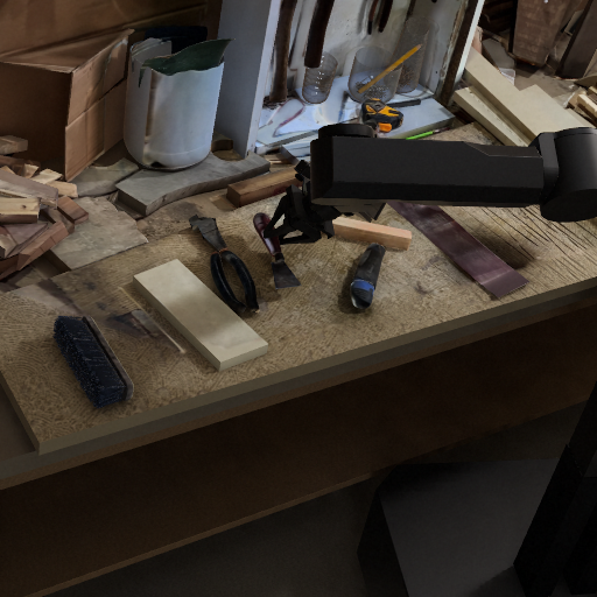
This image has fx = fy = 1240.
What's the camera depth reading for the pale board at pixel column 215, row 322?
Estimated at 6.5 feet.
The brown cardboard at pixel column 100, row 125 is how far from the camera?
The camera is 7.5 feet from the brown cardboard at pixel column 100, row 125.
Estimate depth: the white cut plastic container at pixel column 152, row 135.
Roughly 7.4 feet from the viewpoint.
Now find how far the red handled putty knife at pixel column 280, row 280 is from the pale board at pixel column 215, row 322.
About 0.5 feet, straight-line.
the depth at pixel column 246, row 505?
Roughly 8.1 feet from the viewpoint.
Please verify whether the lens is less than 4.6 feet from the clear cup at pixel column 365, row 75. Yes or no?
No
